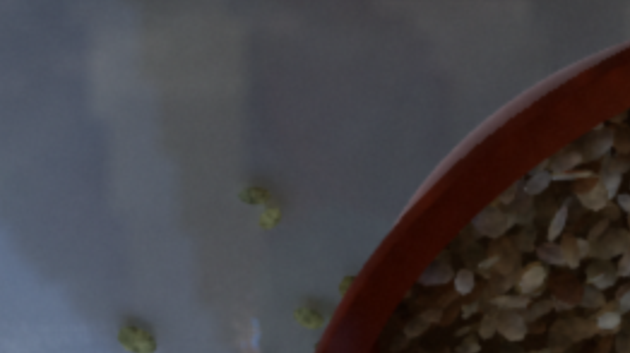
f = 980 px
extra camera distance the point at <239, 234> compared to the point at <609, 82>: 0.091 meters
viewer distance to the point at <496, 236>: 0.135 meters
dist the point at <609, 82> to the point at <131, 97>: 0.099 meters
